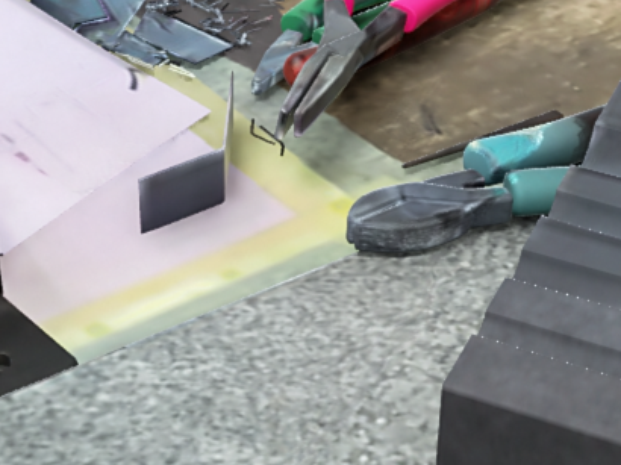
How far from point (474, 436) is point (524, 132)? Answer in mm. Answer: 244
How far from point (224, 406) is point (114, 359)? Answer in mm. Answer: 34
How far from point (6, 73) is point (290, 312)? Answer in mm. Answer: 193
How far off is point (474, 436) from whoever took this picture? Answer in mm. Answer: 232
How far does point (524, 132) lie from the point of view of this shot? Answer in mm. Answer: 466
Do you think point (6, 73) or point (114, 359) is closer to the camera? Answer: point (114, 359)
